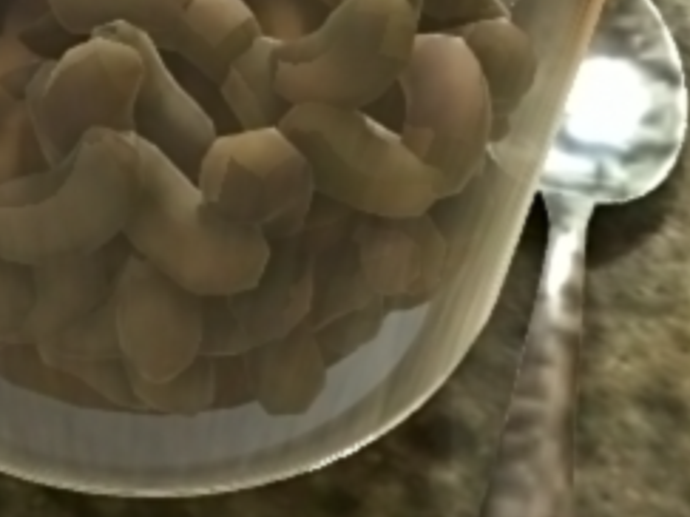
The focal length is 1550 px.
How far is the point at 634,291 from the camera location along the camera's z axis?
0.270 meters

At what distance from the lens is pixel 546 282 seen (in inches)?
9.81

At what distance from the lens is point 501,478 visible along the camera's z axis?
23.0cm

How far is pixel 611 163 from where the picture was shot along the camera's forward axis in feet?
0.940

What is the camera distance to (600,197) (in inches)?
10.84
